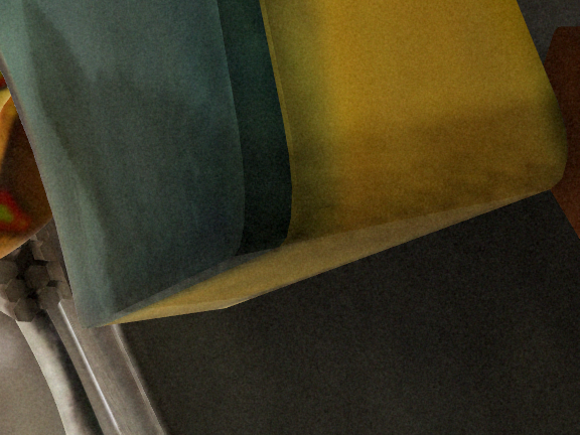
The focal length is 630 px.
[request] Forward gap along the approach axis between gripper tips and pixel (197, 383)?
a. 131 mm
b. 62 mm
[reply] b.
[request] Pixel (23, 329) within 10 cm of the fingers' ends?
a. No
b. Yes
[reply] a.
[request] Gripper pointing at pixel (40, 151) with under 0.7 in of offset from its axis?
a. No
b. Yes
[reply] a.
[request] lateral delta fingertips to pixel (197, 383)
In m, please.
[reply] 0.017 m to the left.
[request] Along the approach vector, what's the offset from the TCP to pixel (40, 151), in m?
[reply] 0.018 m.
